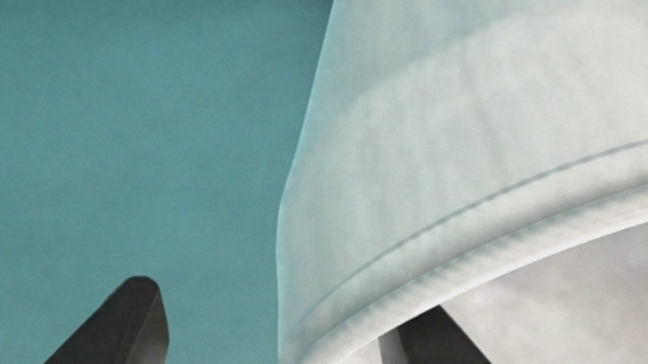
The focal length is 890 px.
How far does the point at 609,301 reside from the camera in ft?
0.456

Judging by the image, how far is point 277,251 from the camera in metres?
0.105

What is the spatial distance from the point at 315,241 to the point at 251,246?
0.123 meters

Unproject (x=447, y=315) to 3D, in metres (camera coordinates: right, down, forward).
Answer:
(0.013, 0.014, 0.096)

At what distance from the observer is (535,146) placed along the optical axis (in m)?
0.076

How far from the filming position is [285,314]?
9.5 cm

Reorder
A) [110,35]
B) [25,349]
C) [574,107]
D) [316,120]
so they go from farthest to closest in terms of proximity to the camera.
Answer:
1. [25,349]
2. [110,35]
3. [316,120]
4. [574,107]

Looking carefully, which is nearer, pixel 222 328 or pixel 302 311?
pixel 302 311

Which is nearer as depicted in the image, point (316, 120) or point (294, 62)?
point (316, 120)

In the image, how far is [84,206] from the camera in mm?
187

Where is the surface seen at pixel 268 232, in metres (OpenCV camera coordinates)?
(-0.013, 0.012, 0.208)

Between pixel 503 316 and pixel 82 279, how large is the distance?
0.110 meters

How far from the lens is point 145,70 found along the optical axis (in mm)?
155

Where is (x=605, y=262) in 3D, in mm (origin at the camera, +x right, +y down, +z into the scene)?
(44, 13, 140)

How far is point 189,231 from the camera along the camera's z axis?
20.2cm

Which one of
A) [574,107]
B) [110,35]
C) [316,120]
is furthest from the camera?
[110,35]

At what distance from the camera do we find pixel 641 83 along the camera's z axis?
0.254 feet

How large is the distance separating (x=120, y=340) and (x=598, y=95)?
0.174 ft

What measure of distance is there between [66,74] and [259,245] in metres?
0.074

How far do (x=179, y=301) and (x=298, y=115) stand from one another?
7.7 centimetres

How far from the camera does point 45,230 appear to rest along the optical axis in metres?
0.191

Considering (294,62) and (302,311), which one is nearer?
(302,311)

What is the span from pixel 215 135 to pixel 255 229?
38 millimetres
